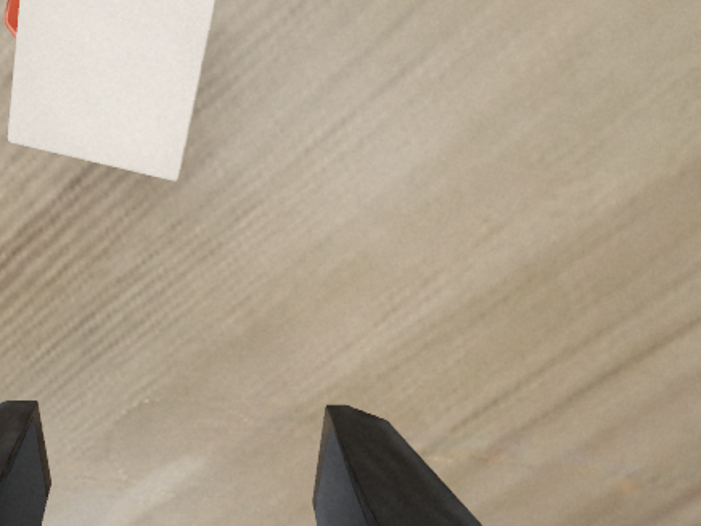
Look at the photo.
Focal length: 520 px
Operator: Has the surface at (158, 283) got more than 5 inches of space between it and the camera?
A. Yes B. No
Robot: A
Operator: Has the surface at (557, 174) got more than 20 inches of space between it and the camera?
A. Yes B. No
Robot: B
Operator: Has the surface at (539, 295) got more than 20 inches of space between it and the camera?
A. Yes B. No
Robot: B
Operator: Has the surface at (213, 0) got more than 1 inch of space between it and the camera?
A. Yes B. No
Robot: A
